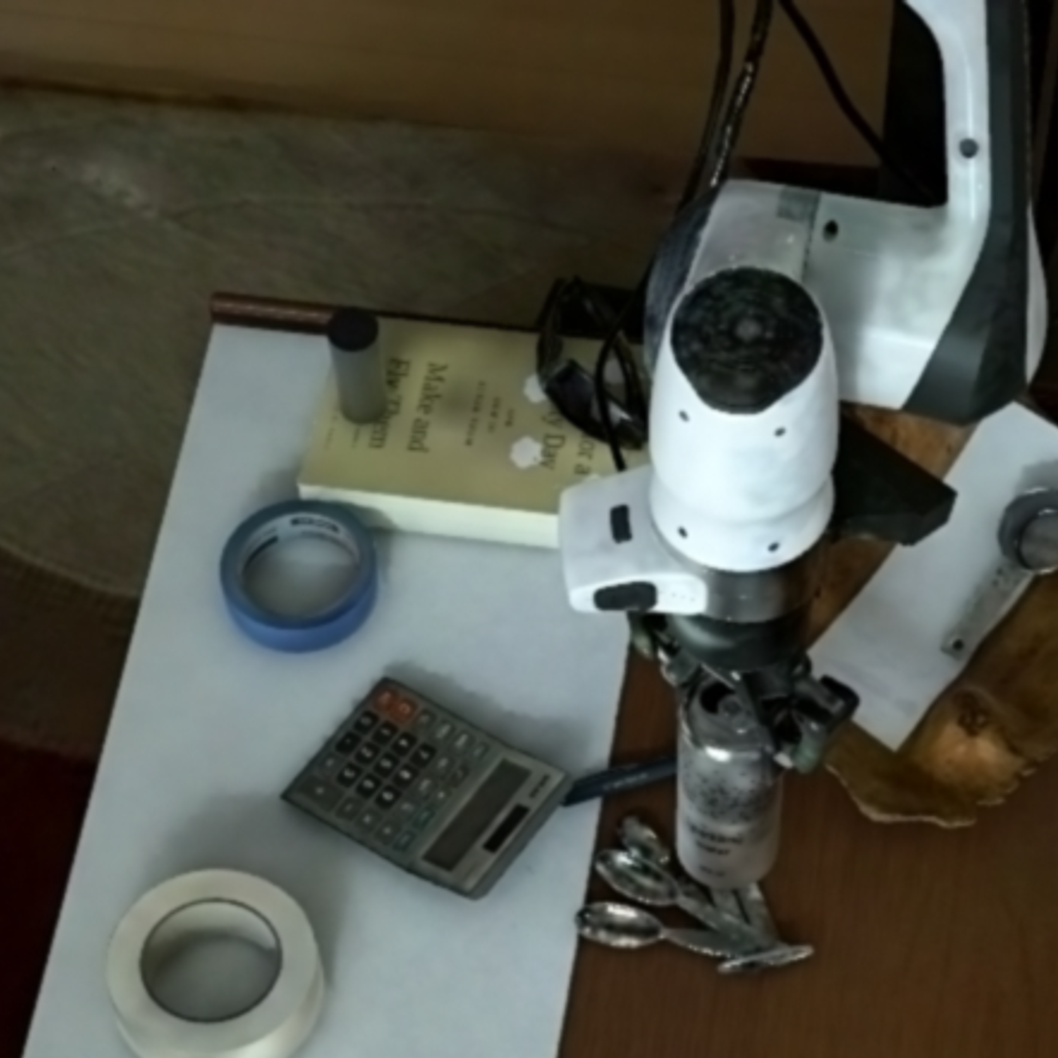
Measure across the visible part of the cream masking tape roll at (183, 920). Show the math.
Real span: about 11.6 cm
Edges: (112, 1002), (318, 950)
Span in pixels = sqrt((318 - 112)^2 + (1002 - 950)^2) = 212 px
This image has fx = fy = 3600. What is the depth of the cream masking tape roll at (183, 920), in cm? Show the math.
Depth = focal length * real span / span in pixels = 3600 * 11.6 / 212 = 197.0 cm
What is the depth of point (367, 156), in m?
2.870
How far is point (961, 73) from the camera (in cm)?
163.2
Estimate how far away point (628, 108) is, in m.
2.923
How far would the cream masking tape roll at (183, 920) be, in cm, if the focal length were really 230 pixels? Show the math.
Depth = focal length * real span / span in pixels = 230 * 11.6 / 212 = 12.6 cm
